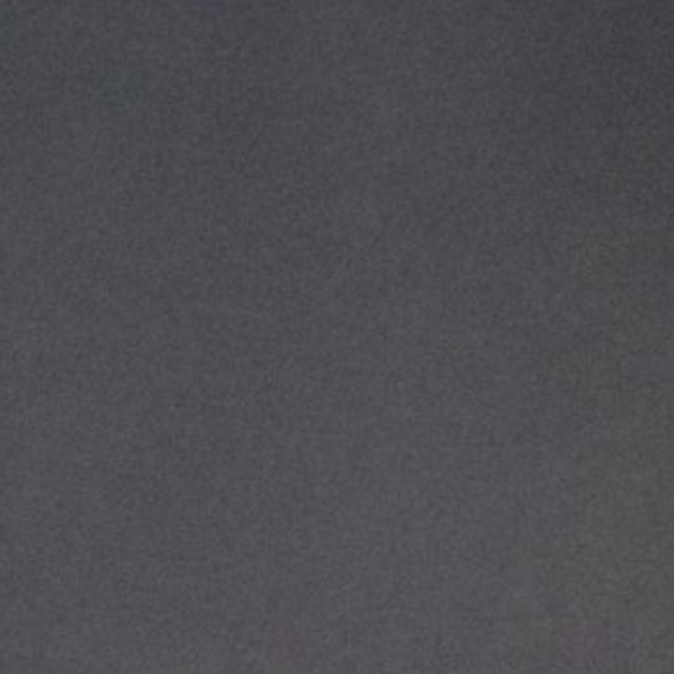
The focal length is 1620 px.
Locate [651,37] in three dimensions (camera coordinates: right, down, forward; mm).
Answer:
(36, -34, 189)

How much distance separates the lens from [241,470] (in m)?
0.210

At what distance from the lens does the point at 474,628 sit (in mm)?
222

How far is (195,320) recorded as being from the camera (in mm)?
200

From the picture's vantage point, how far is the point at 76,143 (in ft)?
0.624

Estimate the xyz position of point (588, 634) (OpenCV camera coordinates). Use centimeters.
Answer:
(3.4, 4.1, 22.3)

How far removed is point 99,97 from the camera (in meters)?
0.188

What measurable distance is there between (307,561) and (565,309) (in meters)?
0.048

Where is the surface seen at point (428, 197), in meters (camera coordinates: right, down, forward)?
(0.011, -0.017, 0.195)

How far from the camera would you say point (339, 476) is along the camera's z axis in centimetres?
21.1

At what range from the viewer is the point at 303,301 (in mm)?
200

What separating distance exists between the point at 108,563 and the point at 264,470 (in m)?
0.025

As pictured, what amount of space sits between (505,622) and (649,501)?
0.026m

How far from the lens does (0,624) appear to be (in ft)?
0.716

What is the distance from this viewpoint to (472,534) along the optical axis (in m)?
0.216

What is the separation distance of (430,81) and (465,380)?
39 mm
